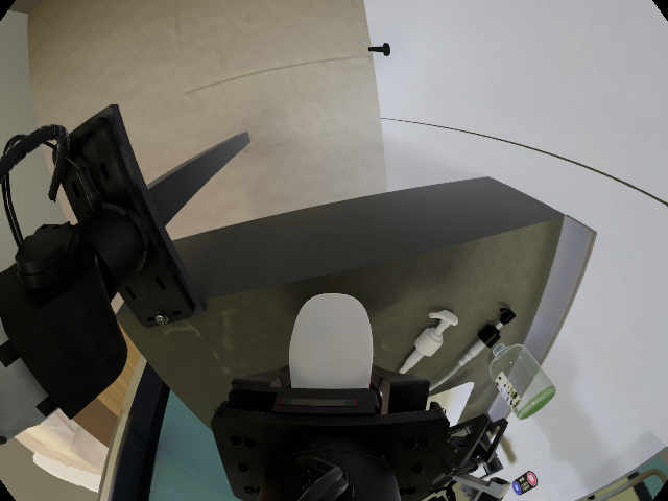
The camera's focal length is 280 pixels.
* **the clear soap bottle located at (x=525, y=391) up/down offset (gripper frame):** 10.8 centimeters down
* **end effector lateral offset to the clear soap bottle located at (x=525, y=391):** 26.3 centimeters right
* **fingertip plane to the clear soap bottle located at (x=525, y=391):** 7.7 centimeters
